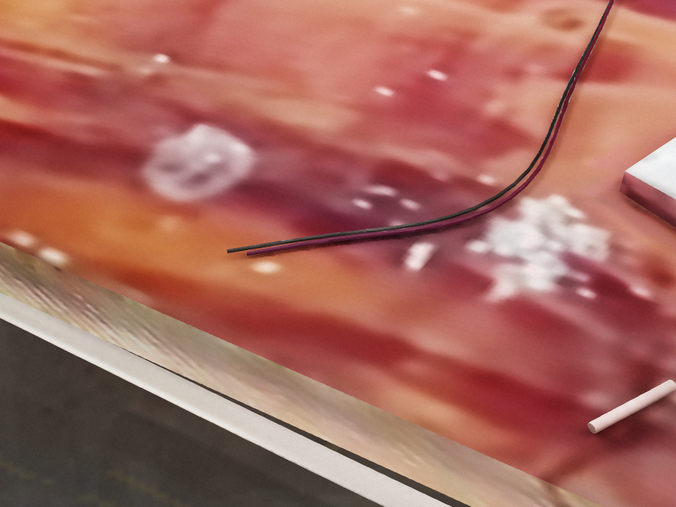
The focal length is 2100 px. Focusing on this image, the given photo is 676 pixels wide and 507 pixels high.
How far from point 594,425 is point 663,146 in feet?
0.246

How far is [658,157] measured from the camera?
42.0 centimetres

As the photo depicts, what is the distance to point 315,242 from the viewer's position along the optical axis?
1.368ft

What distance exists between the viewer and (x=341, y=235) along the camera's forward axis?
16.45 inches

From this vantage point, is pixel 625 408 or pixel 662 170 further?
pixel 662 170

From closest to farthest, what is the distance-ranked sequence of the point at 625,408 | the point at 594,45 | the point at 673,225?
the point at 625,408 → the point at 673,225 → the point at 594,45

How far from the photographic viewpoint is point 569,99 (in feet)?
1.456

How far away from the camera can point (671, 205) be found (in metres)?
0.411

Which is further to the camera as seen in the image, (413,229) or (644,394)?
(413,229)

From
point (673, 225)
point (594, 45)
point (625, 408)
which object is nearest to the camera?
point (625, 408)

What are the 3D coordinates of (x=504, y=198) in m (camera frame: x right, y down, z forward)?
(0.033, -0.011, 0.422)

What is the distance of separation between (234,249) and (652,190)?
8.3 cm

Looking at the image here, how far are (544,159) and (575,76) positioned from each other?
2.9 centimetres

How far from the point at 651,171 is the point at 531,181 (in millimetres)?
25

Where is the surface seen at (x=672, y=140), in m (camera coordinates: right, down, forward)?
(0.067, -0.023, 0.424)

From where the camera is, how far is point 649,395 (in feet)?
1.238

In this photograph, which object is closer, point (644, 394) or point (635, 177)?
point (644, 394)

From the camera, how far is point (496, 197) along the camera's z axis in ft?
1.385

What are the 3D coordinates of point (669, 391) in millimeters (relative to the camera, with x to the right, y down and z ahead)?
(60, 25, 379)

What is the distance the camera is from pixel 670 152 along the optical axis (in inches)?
16.58

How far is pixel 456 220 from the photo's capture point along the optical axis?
418 mm

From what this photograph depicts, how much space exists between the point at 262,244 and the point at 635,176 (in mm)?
75
